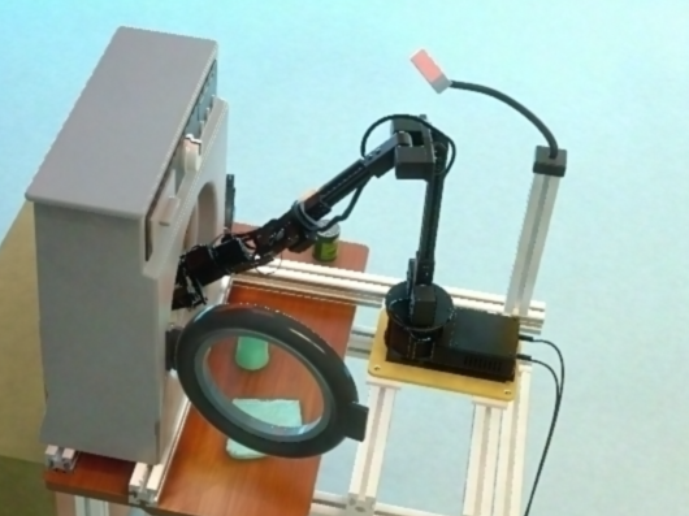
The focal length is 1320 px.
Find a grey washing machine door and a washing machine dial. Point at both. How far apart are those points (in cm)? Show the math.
Grey washing machine door: at (264, 382), depth: about 168.2 cm
Washing machine dial: at (190, 155), depth: about 166.6 cm
Offset in the image plane: about 30.3 cm
Depth offset = 168.2 - 166.6 = 1.6 cm
Distance = sqrt(offset in the image plane^2 + depth offset^2) = sqrt(30.3^2 + 1.6^2) = 30.3 cm
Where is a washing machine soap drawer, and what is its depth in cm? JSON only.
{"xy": [164, 207], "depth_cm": 159.4}
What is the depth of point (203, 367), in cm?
170.0
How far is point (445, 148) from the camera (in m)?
1.73
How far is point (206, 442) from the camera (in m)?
1.88
